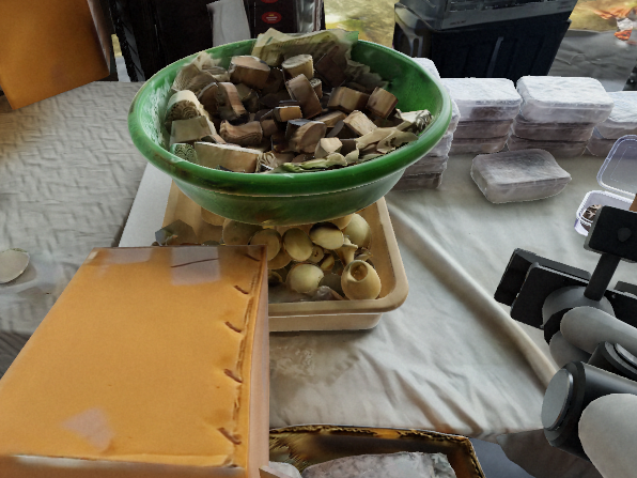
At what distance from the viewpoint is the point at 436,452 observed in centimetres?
52.3

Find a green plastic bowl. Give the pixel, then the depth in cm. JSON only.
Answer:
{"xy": [366, 65], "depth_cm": 72.9}

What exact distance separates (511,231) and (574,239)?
0.092m

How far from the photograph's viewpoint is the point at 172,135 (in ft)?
1.988

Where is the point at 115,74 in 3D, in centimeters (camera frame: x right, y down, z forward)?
(-92.7, -74.6, 186.4)

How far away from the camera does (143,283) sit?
0.409 metres

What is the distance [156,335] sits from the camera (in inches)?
13.83

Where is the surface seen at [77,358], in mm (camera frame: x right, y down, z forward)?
(-189, 93, 320)

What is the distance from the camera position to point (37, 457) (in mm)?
246

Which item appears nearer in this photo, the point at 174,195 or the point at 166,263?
the point at 166,263

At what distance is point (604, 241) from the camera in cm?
43.6

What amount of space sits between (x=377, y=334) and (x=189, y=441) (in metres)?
0.398

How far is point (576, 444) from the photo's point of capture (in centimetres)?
32.8

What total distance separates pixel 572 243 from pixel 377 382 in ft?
1.358

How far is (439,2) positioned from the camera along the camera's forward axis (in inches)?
79.22

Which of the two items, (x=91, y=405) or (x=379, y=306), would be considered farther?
(x=379, y=306)

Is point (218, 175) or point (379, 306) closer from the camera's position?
point (218, 175)

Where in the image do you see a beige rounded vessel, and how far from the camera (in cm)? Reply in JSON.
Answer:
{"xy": [357, 284], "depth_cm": 55.9}

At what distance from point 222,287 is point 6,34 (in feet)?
3.567
